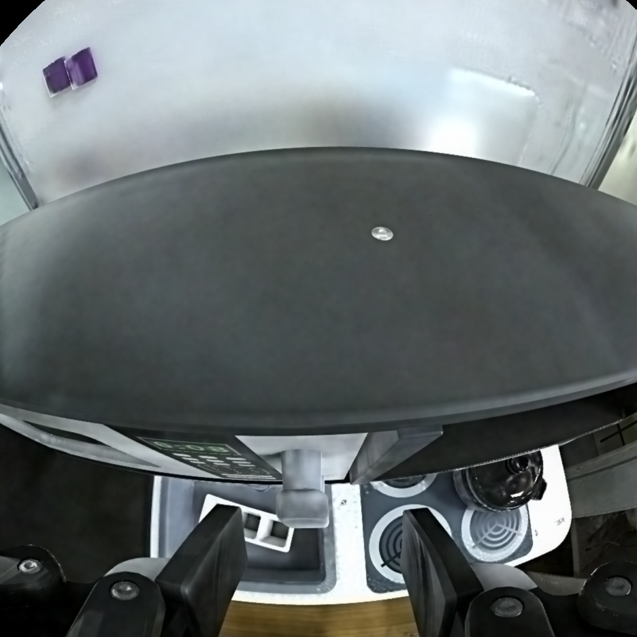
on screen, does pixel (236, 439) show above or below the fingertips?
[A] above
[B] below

A

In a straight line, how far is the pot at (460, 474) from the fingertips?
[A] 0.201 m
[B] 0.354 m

B

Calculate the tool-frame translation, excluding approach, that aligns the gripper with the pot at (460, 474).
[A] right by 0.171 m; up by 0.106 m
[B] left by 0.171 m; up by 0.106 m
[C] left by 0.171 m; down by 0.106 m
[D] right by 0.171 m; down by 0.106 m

D

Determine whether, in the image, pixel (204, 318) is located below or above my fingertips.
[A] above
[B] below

A

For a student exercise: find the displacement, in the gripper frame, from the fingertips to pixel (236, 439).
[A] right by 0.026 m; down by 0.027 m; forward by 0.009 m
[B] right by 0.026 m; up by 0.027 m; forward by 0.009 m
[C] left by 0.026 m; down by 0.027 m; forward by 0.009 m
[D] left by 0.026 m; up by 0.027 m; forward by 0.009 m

D

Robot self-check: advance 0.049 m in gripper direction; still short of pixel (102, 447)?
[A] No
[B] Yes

B

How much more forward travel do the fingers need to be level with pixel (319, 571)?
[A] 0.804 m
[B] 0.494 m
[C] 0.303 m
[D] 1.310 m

C

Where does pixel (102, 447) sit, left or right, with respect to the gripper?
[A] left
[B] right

A

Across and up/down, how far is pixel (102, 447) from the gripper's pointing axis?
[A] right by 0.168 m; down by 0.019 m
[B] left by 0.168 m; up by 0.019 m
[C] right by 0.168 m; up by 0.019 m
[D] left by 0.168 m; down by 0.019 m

D

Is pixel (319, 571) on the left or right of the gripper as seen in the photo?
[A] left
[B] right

A

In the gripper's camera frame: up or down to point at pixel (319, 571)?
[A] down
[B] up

A

